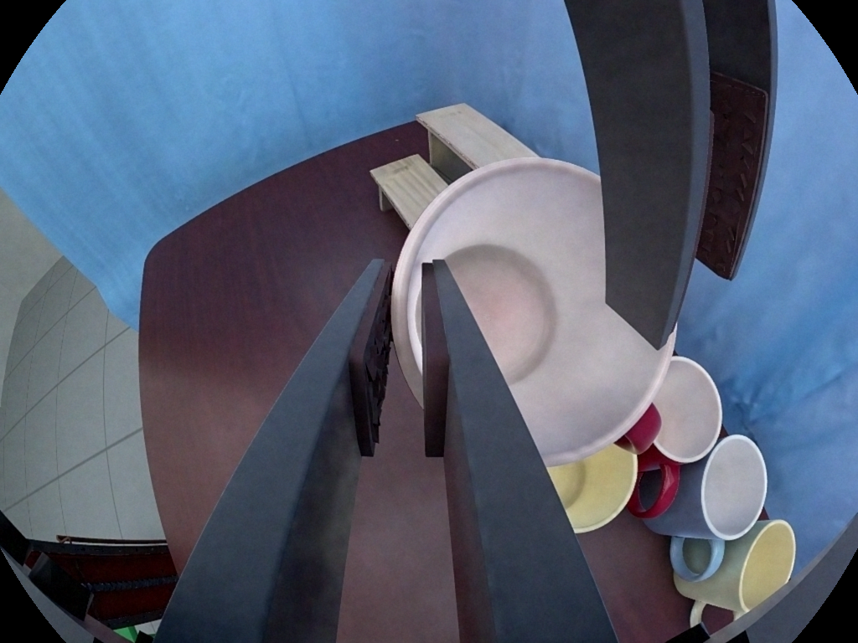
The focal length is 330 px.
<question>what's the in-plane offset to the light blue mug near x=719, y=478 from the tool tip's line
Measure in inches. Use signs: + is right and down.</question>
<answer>(10.7, 7.1)</answer>
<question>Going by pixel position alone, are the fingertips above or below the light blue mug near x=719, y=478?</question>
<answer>above</answer>
